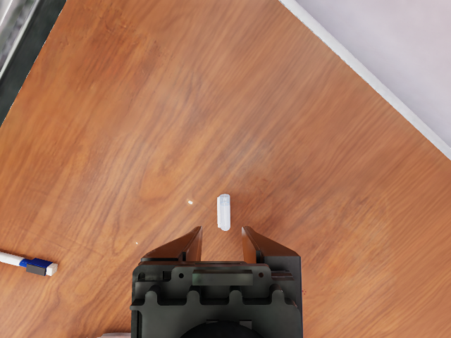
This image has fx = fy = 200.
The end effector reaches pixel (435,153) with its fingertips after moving 24.0 cm to the right, 8.8 cm up and 2.9 cm forward.
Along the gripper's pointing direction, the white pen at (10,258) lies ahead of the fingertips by 5.4 cm.
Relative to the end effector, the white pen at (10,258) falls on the left.
